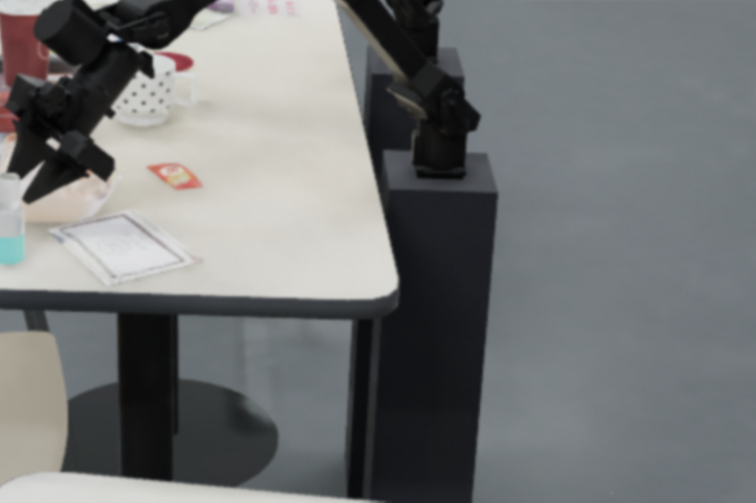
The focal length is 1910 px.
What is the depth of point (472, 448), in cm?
260.4
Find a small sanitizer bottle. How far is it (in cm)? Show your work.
Pixel: (10, 252)
Endpoints: (8, 202), (8, 263)
Size in pixels = 263 - 202 = 61 px
Actual size: about 7.4 cm
Distance from the camera = focal length * actual size / size in pixels = 1910 * 7.4 / 61 = 231.7 cm
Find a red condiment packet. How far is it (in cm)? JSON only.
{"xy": [187, 178], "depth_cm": 246.4}
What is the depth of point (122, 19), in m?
2.212
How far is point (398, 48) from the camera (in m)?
2.401
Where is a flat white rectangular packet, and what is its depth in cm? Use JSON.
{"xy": [110, 238], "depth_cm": 229.1}
